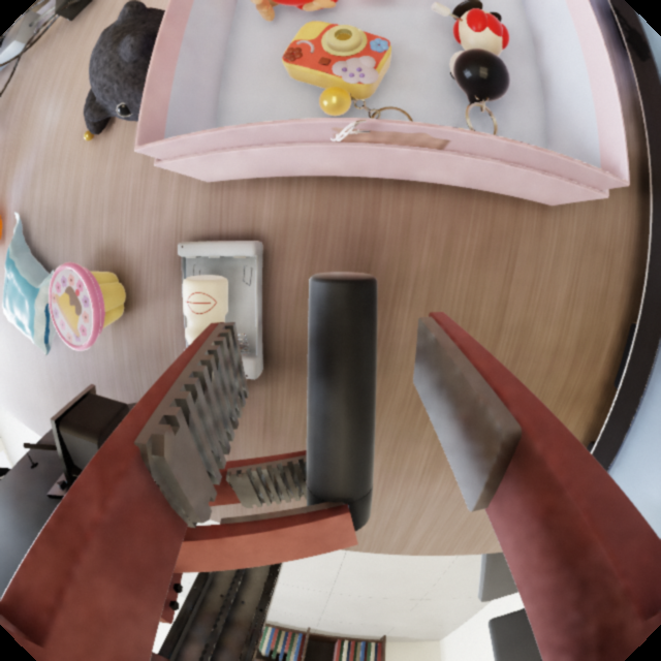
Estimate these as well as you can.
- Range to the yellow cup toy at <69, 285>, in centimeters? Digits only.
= 13.7
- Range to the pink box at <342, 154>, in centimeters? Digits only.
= 10.4
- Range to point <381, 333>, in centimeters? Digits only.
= 16.4
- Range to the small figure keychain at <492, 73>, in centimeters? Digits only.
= 9.0
